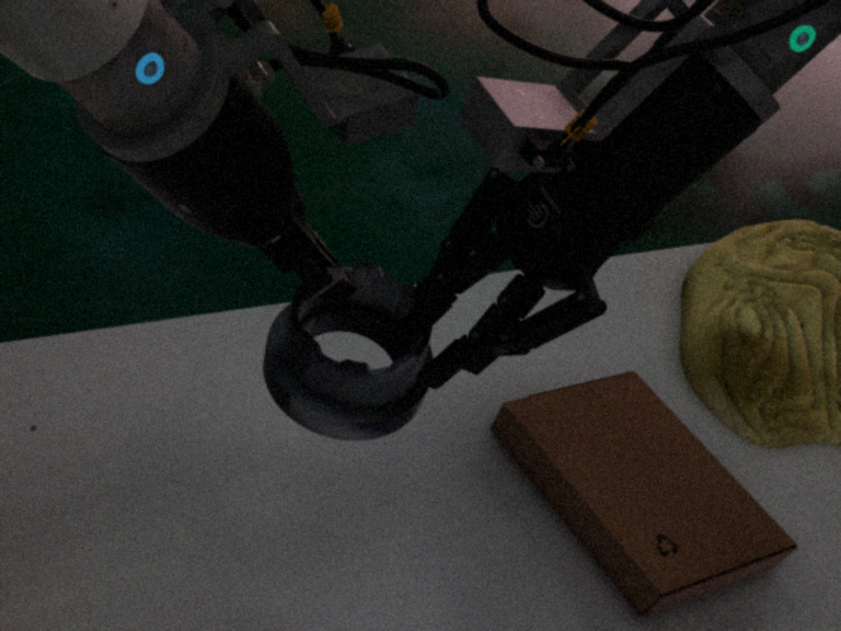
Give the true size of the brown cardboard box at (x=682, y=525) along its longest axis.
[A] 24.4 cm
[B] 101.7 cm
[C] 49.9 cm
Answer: A
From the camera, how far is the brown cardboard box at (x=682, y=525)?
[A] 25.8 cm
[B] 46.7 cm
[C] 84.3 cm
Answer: C
